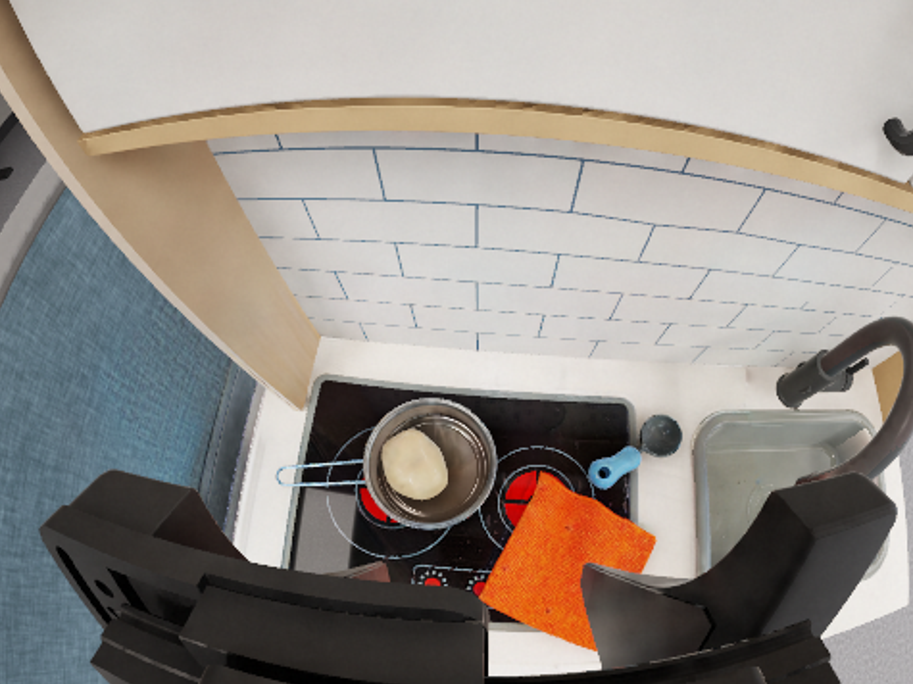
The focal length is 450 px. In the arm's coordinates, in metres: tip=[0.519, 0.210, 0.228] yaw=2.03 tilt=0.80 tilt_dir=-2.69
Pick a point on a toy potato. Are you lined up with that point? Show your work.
Toy potato: at (418, 464)
Where the gripper would land if it went straight down: (482, 557)
Offset right in the image: about -0.045 m
Offset up in the image: about 0.066 m
Image right, in the arm's axes = (cos(yaw), sin(yaw)) = (cos(2.03), sin(2.03)) = (-0.443, 0.896)
Image up, in the arm's axes = (-sin(yaw), cos(yaw)) = (-0.896, -0.443)
Move = offset right * image right + offset up * image up = -0.045 * (-0.443, 0.896) + 0.066 * (-0.896, -0.443) = (-0.039, -0.070) m
Target = tip + move = (0.519, 0.210) + (-0.039, -0.070) = (0.480, 0.140) m
Length of the move = sqrt((-0.039)^2 + (-0.070)^2) = 0.080 m
Lined up (within 0.02 m)? 0.080 >= 0.02, so no
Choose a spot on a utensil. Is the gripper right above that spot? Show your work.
Utensil: at (667, 431)
Where the gripper would land if it went straight down: (482, 557)
Offset right in the image: about 0.157 m
Offset up in the image: about 0.096 m
Image right, in the arm's axes = (cos(yaw), sin(yaw)) = (cos(2.03), sin(2.03)) = (-0.443, 0.896)
Image up, in the arm's axes = (-sin(yaw), cos(yaw)) = (-0.896, -0.443)
Move = offset right * image right + offset up * image up = 0.157 * (-0.443, 0.896) + 0.096 * (-0.896, -0.443) = (-0.156, 0.098) m
Target = tip + move = (0.519, 0.210) + (-0.156, 0.098) = (0.363, 0.308) m
Length of the move = sqrt((-0.156)^2 + 0.098^2) = 0.184 m
Lined up (within 0.02 m)? 0.184 >= 0.02, so no
